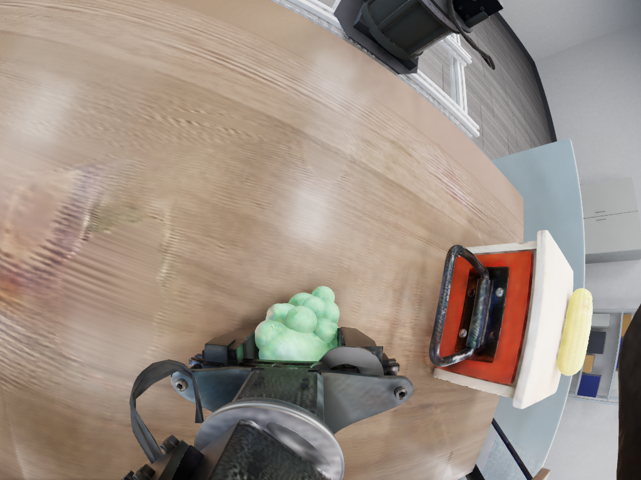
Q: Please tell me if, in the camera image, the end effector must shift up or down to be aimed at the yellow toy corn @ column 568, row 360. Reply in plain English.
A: Down, in its own frame.
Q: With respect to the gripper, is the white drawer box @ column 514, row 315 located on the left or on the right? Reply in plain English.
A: Right, judging by the image.
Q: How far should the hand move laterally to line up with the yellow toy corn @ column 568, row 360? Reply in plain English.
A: Close to 26.1 centimeters right.
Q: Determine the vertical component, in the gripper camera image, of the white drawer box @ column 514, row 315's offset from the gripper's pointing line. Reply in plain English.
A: Go 0.2 centimeters up.
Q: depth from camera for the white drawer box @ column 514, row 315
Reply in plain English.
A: Its depth is about 19.3 centimeters.
